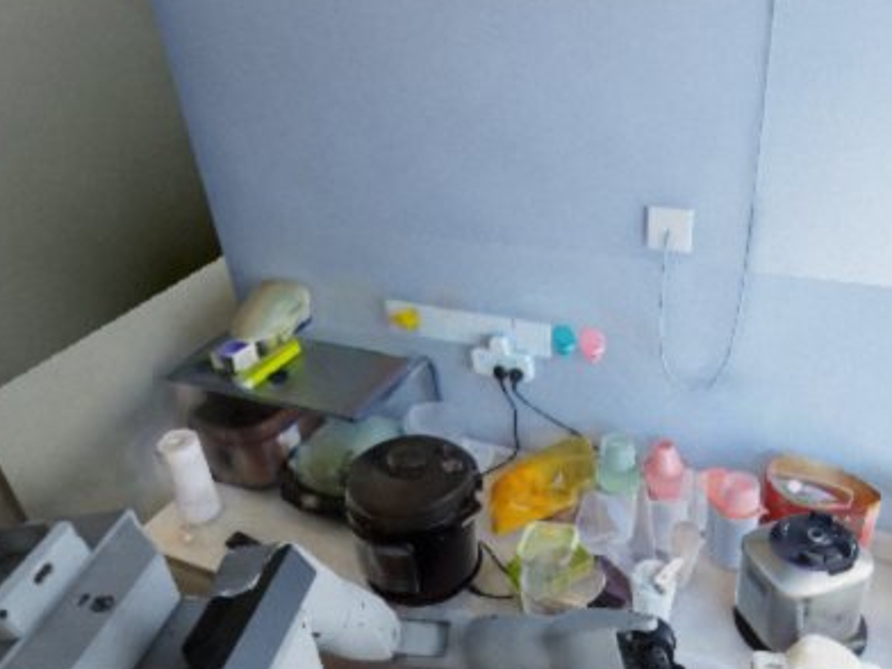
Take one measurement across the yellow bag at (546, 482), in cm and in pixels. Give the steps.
Actual span ≈ 26.4 cm
Opposite edges: (489, 500), (596, 468)
Span in the image = sqrt((596 - 489)^2 + (500 - 468)^2) = 112 px
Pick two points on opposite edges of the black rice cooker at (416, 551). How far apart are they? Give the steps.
Actual span ≈ 25.8 cm
Opposite edges: (359, 568), (477, 535)
Span in the image = sqrt((477 - 359)^2 + (568 - 535)^2) = 123 px
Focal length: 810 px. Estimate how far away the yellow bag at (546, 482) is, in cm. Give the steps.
Distance from the camera = focal length * actual span / span in the image = 810 * 26.4 / 112 = 190.9 cm
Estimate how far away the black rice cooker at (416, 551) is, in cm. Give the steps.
Distance from the camera = focal length * actual span / span in the image = 810 * 25.8 / 123 = 169.9 cm
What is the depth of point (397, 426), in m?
2.174
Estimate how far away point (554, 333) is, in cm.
184.7
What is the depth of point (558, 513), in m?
1.908
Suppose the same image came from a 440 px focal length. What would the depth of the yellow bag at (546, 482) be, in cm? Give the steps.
Distance from the camera = focal length * actual span / span in the image = 440 * 26.4 / 112 = 103.7 cm
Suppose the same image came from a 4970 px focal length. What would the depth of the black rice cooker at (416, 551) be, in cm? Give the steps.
Distance from the camera = focal length * actual span / span in the image = 4970 * 25.8 / 123 = 1042.5 cm
